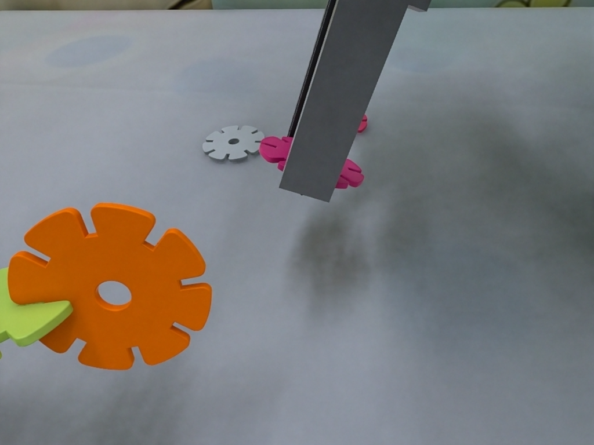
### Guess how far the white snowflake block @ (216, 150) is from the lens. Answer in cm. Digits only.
19.9

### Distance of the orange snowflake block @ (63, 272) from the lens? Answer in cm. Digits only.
6.4

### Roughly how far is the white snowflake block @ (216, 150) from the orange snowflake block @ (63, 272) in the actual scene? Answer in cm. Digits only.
14.3

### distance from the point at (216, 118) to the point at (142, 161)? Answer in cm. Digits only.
5.2

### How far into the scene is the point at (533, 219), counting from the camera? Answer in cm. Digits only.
15.3

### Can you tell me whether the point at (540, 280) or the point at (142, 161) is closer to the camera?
point at (540, 280)

